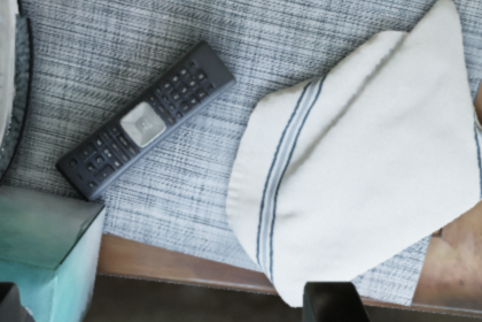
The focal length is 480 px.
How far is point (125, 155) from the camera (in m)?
0.450
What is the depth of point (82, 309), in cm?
46.9
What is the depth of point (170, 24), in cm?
45.6
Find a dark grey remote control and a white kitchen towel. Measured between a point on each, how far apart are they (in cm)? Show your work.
Dark grey remote control: at (110, 138), depth ~ 44.8 cm
White kitchen towel: at (410, 132), depth ~ 45.1 cm
Offset in the image plane ~ 28.1 cm
Depth offset = 45.1 - 44.8 = 0.3 cm
Straight-line distance = sqrt(offset in the image plane**2 + depth offset**2) = sqrt(28.1**2 + 0.3**2) = 28.1 cm
